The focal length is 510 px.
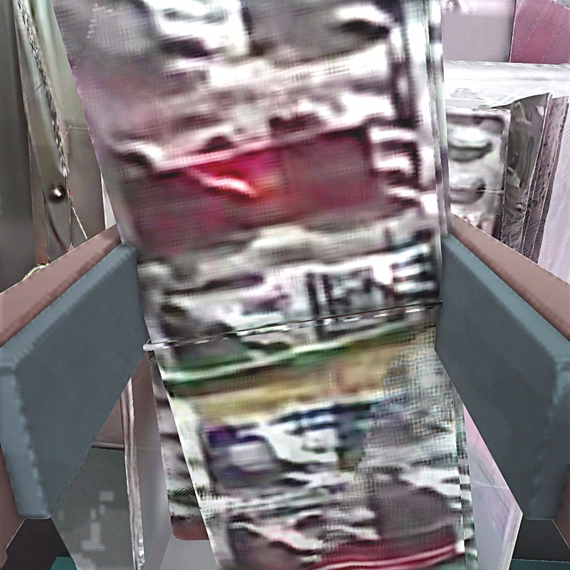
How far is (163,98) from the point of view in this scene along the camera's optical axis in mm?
77

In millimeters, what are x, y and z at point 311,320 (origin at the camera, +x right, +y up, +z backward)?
(5, -6, -88)

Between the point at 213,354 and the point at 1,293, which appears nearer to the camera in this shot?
the point at 1,293

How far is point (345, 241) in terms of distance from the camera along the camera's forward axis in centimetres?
8.4

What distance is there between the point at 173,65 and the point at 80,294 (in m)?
0.036

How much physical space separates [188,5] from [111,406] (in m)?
0.059

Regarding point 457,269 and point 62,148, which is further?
point 62,148

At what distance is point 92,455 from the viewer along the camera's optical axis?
0.746 meters

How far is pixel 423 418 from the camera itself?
9.5 centimetres

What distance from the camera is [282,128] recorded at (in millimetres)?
79

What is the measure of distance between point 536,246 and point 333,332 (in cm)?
13.1

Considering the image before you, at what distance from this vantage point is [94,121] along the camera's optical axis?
0.079 meters

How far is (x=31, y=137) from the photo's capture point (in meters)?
0.247

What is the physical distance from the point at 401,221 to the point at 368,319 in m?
0.018

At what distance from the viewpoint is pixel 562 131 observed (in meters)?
0.173

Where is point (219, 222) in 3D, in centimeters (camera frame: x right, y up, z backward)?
(-1.1, 1.0, -8.4)

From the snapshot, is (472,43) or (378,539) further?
(472,43)
